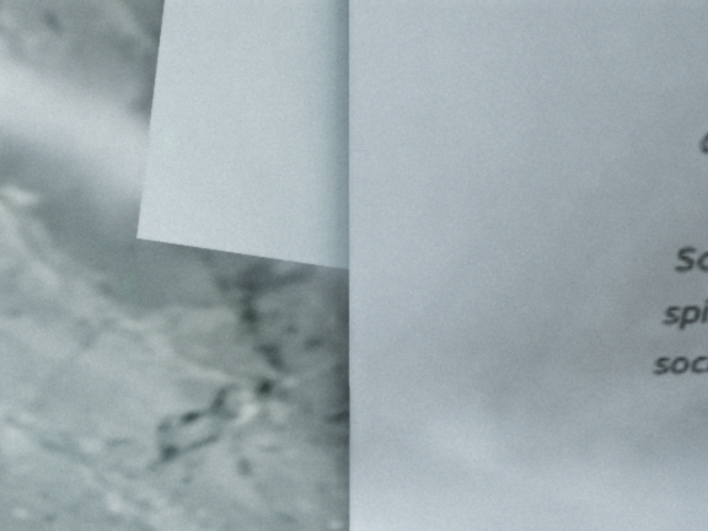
- distance from camera to the spot at pixel <685, 486> (centimetres)?
- 12.3 cm
- distance from camera to the spot at pixel <46, 407> (centimetres)?
- 12.0 cm
- distance from camera to the spot at pixel <618, 350> (centimetres)?
- 11.2 cm
- distance from camera to the spot at pixel <675, 1> (centimetres)?
- 9.2 cm
